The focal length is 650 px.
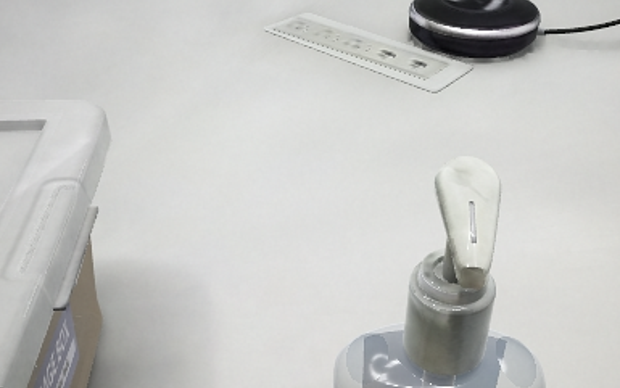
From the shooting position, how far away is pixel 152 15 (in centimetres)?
75.4

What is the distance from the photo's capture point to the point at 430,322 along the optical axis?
18.6cm

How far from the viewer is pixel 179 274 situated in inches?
15.89

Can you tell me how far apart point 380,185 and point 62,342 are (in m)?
0.255

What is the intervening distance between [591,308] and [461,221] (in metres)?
0.255

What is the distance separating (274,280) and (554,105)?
322mm

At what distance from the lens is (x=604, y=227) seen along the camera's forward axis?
1.391 ft

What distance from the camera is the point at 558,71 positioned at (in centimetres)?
62.1

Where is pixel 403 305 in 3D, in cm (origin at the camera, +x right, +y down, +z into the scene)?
(5.5, 6.5, 37.3)

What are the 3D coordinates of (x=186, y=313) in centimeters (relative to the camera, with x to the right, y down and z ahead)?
(-7.0, 6.8, 37.6)

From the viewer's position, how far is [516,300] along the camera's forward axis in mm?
372

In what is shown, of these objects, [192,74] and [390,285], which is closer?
[390,285]

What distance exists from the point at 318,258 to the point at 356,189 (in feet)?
0.263

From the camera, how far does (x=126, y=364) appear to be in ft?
1.141

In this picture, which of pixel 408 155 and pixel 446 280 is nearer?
pixel 446 280

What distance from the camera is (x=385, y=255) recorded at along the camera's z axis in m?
0.410

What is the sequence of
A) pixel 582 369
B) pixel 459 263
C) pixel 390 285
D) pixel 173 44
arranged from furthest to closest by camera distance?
1. pixel 173 44
2. pixel 390 285
3. pixel 582 369
4. pixel 459 263
